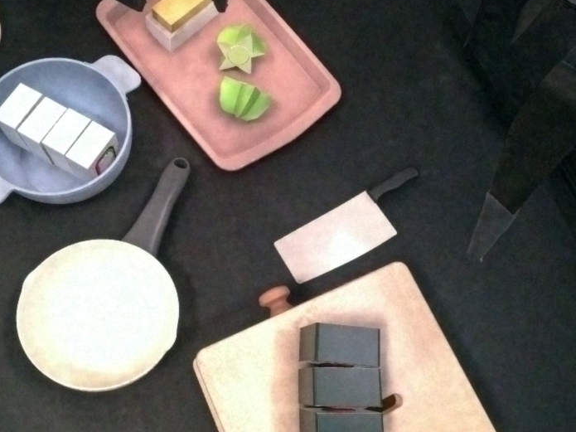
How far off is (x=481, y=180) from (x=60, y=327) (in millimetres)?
404

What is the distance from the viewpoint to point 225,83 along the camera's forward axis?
42.1 cm

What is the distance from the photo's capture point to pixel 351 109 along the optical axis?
1.571 ft

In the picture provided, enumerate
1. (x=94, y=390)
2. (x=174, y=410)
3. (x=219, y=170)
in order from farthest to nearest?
(x=219, y=170)
(x=174, y=410)
(x=94, y=390)

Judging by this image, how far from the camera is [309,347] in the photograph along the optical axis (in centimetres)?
26.0

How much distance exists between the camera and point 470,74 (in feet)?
1.710

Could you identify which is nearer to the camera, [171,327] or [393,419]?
[393,419]

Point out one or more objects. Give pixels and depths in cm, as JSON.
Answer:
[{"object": "white pan", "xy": [119, 292], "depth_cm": 37.2}, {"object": "cleaver", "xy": [352, 220], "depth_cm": 43.4}, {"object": "green sushi slice", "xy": [321, 430], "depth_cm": 23.5}, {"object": "green toy", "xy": [235, 94], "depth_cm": 42.3}, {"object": "white sushi slice", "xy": [31, 136], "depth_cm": 34.9}]

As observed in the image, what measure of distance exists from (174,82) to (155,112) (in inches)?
1.40

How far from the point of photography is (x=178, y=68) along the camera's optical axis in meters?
0.452

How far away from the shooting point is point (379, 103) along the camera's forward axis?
48.7cm

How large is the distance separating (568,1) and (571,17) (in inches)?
12.67

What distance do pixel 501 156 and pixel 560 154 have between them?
0.060ft

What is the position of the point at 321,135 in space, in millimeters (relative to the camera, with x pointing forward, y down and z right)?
(463, -76, 31)

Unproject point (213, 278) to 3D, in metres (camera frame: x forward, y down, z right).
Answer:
(0.396, 0.053, -0.064)

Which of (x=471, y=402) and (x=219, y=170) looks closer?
(x=471, y=402)

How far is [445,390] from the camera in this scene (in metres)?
0.294

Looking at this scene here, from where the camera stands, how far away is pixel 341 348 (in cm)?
25.1
